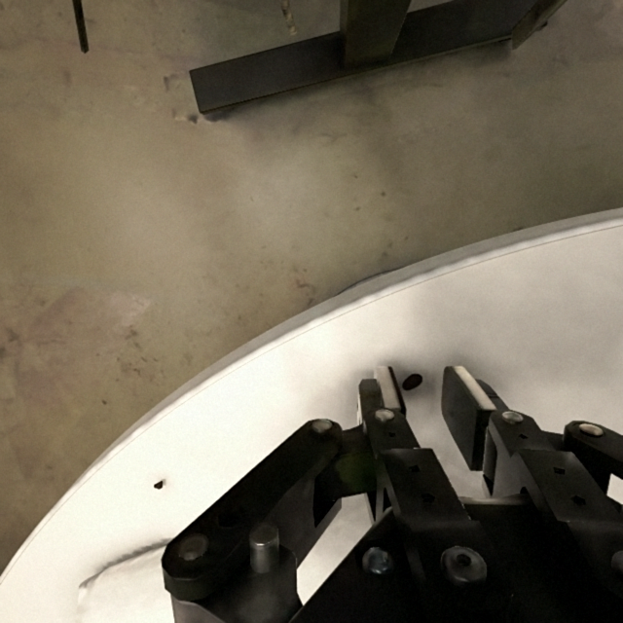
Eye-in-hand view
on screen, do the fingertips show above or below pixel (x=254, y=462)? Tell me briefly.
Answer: In the image, the fingertips are above pixel (x=254, y=462).
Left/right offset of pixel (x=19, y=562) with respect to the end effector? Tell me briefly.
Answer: 18.8 cm left, roughly.
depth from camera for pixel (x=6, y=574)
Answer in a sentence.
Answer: I'd estimate 21.3 cm.
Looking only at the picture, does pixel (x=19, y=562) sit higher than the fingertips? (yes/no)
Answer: No.
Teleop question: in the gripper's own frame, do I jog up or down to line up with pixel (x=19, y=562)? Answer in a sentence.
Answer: To aim directly at pixel (x=19, y=562), the end effector must shift, in its own frame, down.
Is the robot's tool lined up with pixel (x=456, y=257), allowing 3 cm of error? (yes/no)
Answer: no
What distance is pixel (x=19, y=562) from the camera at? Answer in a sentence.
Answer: I'd estimate 21.1 cm.
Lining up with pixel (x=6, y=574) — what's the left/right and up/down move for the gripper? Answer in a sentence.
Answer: The offset is 19.7 cm left and 11.2 cm down.
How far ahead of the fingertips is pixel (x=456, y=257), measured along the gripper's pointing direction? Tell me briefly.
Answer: Around 1.7 cm forward.
